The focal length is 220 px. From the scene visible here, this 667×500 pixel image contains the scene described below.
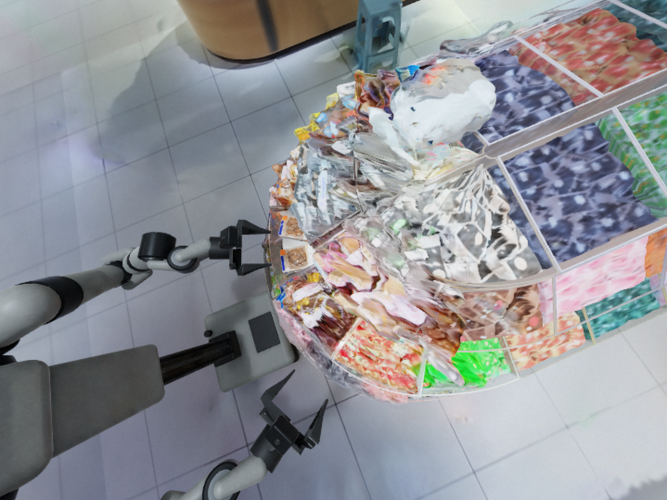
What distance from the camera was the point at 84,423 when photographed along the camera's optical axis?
490 mm

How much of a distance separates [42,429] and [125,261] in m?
0.350

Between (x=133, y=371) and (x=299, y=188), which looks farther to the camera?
(x=133, y=371)

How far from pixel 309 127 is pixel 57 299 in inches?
30.69

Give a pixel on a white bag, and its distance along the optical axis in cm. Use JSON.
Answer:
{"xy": [429, 102], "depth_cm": 34.7}

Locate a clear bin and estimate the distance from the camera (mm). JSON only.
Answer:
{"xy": [494, 341], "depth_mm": 437}

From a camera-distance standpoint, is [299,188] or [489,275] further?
[299,188]

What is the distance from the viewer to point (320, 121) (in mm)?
560

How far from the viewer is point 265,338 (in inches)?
54.17

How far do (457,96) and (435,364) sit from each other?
1.425ft

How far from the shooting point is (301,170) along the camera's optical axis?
500mm

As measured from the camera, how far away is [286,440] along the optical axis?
35.9 cm

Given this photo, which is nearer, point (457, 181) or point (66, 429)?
point (457, 181)

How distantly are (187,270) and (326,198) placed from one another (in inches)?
14.16

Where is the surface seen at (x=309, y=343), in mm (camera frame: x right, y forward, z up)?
(-93, 923, -378)

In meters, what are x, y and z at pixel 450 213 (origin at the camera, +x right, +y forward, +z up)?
(0.209, 0.394, 0.065)

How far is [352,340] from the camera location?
2.099ft

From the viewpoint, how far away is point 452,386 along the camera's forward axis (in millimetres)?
637

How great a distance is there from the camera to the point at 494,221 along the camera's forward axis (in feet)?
1.324
